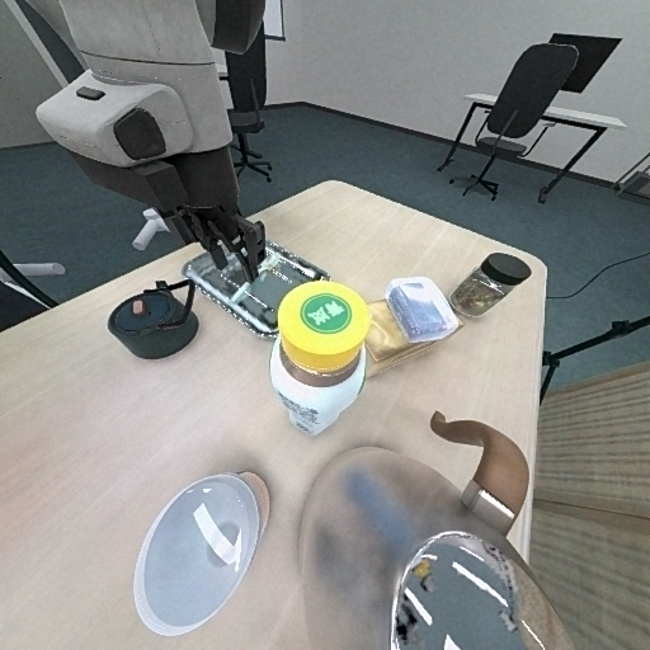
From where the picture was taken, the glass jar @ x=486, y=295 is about 0.32 m away.
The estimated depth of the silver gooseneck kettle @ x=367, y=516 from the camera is 0.11 m.
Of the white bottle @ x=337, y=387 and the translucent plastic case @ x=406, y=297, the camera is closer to the white bottle.
